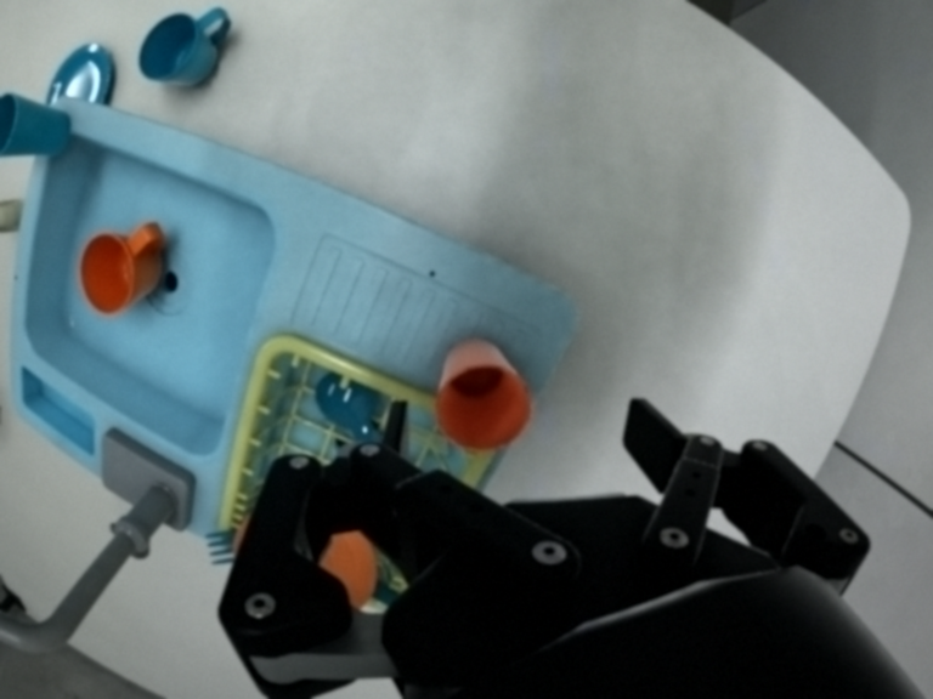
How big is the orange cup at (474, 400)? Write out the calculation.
Physical size ≈ 4.0 cm
Endpoints: (439, 428), (513, 370)
Size in the image = sqrt((513 - 439)^2 + (428 - 370)^2) = 94 px
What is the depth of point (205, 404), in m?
0.28
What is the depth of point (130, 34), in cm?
22.0
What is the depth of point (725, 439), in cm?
36.2
